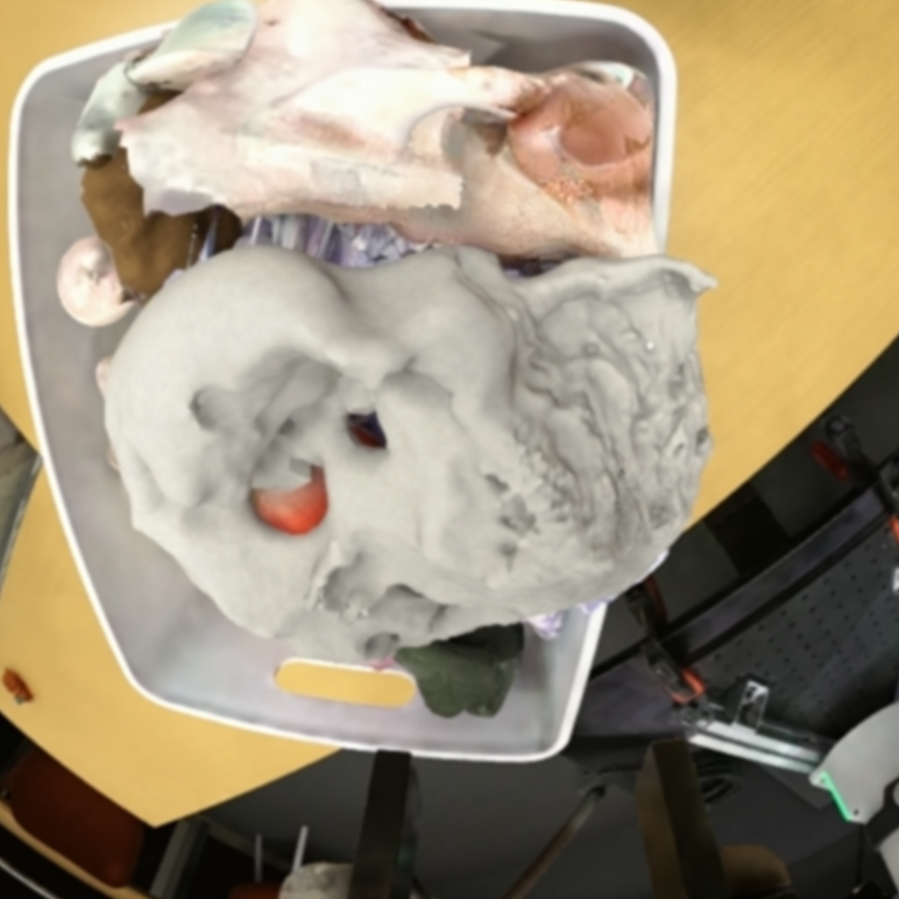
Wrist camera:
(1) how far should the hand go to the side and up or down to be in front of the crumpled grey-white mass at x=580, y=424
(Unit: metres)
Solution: Right 0.018 m, then up 0.046 m
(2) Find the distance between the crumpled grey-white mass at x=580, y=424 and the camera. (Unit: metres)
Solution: Roughly 0.155 m
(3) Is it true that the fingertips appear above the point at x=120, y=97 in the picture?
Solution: No
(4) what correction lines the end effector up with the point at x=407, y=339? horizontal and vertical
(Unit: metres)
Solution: Left 0.027 m, then up 0.077 m
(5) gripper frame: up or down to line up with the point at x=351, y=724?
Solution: Down
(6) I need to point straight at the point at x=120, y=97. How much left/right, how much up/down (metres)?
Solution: Left 0.129 m, then up 0.155 m
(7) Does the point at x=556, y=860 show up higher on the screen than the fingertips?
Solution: No
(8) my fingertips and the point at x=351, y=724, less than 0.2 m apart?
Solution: No
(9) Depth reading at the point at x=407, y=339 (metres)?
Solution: Roughly 0.118 m
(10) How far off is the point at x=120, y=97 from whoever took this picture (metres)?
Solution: Roughly 0.125 m
